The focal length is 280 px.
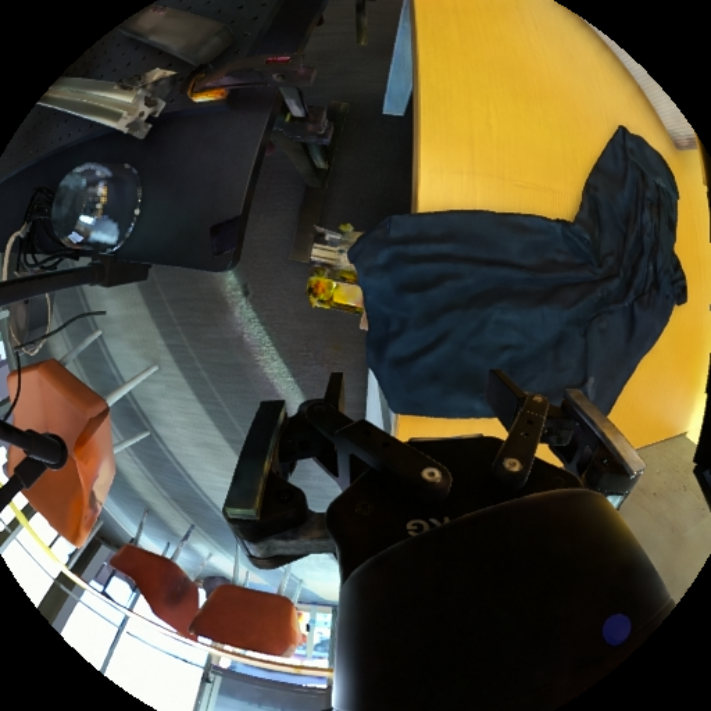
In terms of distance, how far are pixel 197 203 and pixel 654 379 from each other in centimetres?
64.2

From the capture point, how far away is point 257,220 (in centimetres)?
87.4

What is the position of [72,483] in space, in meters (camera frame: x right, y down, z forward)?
(-1.222, 0.556, 0.671)

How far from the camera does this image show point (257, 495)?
2.52 inches

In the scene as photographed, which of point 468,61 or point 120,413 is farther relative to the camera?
point 120,413

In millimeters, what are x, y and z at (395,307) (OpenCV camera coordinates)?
(34, -42, 240)

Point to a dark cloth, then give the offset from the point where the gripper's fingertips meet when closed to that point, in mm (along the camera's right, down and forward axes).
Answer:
[590, 333], offset (233, -38, 71)

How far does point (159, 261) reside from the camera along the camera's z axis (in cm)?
19.5

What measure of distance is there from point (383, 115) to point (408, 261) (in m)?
0.934

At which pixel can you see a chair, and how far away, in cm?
[61, 399], 63.7 cm

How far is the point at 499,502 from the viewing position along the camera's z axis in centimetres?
6.4

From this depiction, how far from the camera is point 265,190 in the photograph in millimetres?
840

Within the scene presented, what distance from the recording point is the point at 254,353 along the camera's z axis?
1.036 metres

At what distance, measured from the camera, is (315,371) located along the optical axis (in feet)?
3.466

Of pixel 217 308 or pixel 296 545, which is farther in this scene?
pixel 217 308

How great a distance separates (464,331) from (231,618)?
1.718 metres

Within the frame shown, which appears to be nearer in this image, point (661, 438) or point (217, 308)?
point (661, 438)

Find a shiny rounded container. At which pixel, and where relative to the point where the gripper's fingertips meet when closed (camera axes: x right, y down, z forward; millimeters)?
(110, 208), offset (-240, -135, -25)

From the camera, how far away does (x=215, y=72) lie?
4.47 inches
